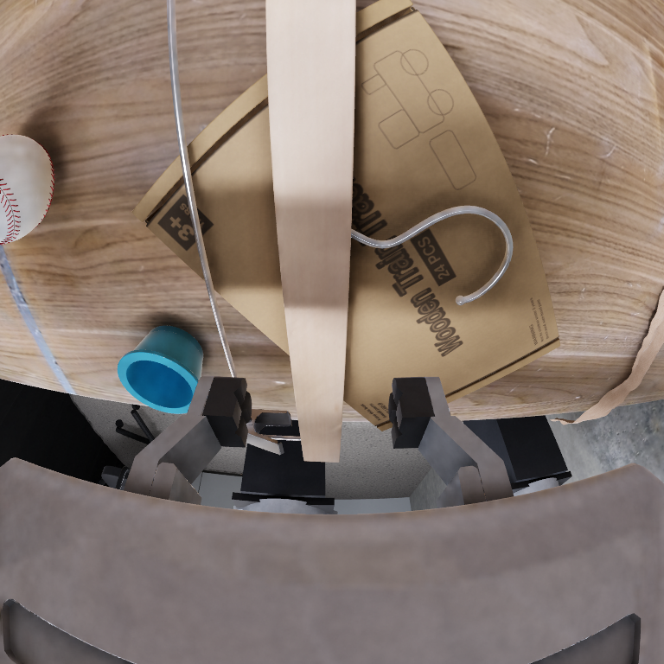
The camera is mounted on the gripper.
Q1. How much left-right adjustment before the fingers are lined up with the beige wrap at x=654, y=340?
A1. 400 mm right

Q2. Is the blue round container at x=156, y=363 leftwards compared to the claw? True or false?
A2. true

Q3. left or right of the gripper, the surface at x=495, y=335?
A3. right

Q4. how far r the fingers from the wooden hanger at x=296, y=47
A4. 112 mm

Q5. Is the surface at x=357, y=98 within a radius of 80 mm around the gripper fingertips? True or false?
A5. false

Q6. Could you tell me how far to the left or right the surface at x=621, y=315 is from the fingers?
A6. 301 mm right

